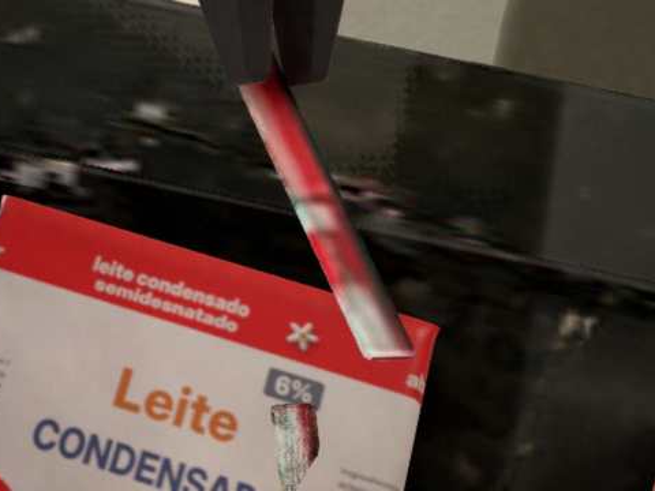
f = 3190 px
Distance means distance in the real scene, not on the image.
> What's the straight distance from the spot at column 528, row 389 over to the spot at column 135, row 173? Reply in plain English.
approx 9.8 cm
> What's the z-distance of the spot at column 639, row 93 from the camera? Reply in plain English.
104.1 cm or so.
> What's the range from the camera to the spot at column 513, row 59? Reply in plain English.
It's 105.5 cm away.
